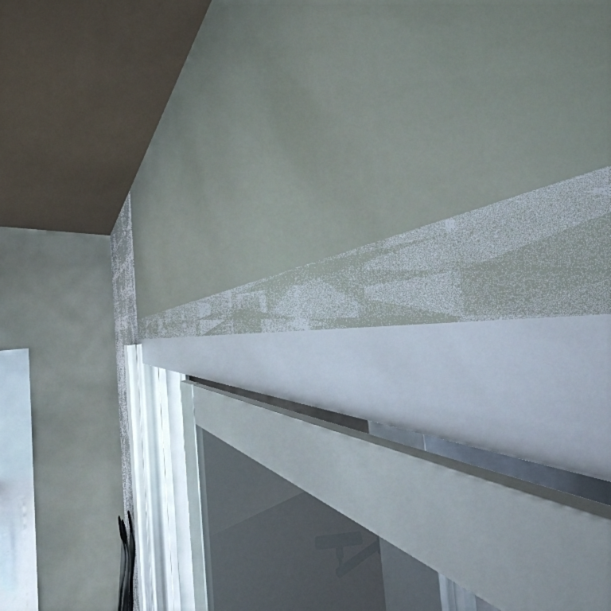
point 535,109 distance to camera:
12.3 cm
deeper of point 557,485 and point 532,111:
Point 557,485
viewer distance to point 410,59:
16.5 cm
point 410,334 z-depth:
17.0 cm
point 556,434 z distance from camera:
12.1 cm
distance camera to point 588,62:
11.0 cm
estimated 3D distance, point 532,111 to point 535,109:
0.1 cm
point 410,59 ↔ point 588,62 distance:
8.2 cm
